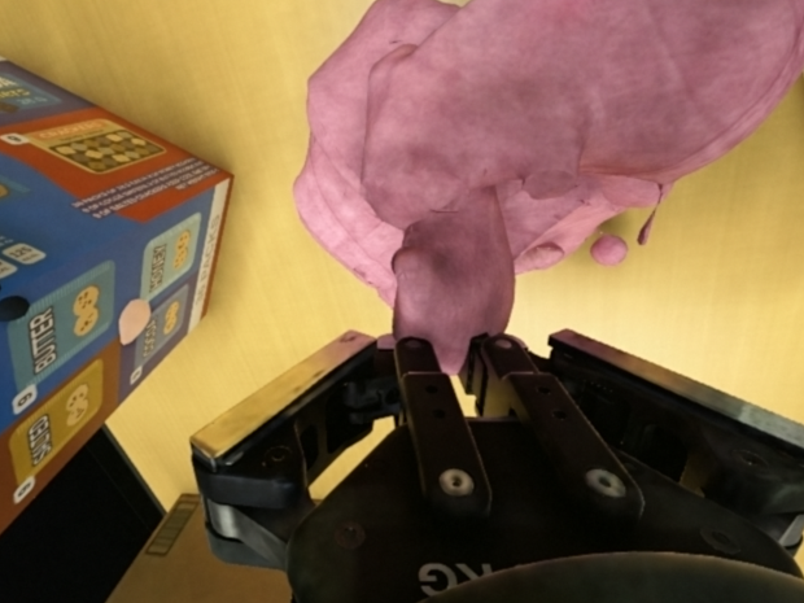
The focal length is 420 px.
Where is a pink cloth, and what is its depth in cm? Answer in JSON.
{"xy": [563, 69], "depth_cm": 11.2}
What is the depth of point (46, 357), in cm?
20.6
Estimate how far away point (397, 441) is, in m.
0.092
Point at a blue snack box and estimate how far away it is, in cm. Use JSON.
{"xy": [79, 175], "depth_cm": 25.1}
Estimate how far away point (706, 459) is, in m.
0.087
